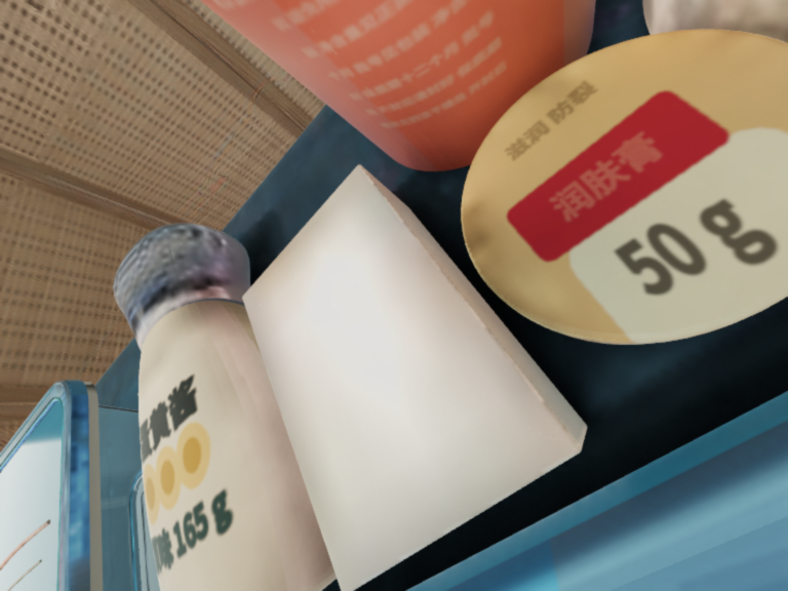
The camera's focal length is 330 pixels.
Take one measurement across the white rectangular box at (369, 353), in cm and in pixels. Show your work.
Real size ≈ 9.1 cm
Opposite edges: (296, 233), (470, 519)
Apparent size = √((470 − 296)² + (519 − 233)²) = 335 px
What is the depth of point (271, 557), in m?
0.08
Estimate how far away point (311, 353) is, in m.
0.10
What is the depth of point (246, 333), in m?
0.12
